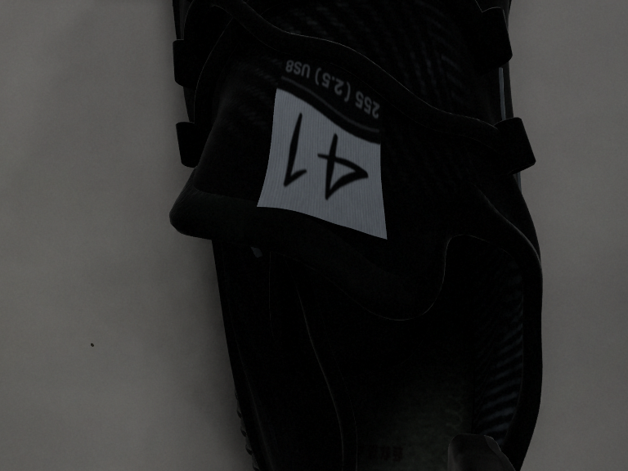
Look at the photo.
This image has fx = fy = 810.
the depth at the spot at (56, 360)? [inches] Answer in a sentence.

The spot at (56, 360) has a depth from the camera of 10.6 in.

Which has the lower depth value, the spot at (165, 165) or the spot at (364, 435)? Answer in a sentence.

The nearer to the camera, of the spot at (165, 165) and the spot at (364, 435), is the spot at (364, 435).

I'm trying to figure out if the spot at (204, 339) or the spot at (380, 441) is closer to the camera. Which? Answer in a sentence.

Weighing the spot at (204, 339) against the spot at (380, 441) for camera distance, the nearer is the spot at (380, 441).

